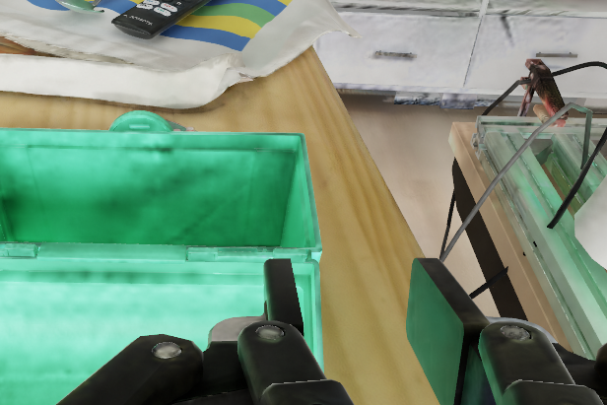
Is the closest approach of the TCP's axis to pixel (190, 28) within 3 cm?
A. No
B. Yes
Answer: A. No
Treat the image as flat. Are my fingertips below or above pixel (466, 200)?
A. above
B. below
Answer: B. below
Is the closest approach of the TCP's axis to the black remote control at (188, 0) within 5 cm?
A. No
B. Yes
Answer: A. No
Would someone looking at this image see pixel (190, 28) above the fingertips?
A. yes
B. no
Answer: A. yes
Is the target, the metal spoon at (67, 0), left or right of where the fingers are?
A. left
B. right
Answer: A. left
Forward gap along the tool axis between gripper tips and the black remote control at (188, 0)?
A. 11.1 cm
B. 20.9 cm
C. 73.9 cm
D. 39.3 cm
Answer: D. 39.3 cm
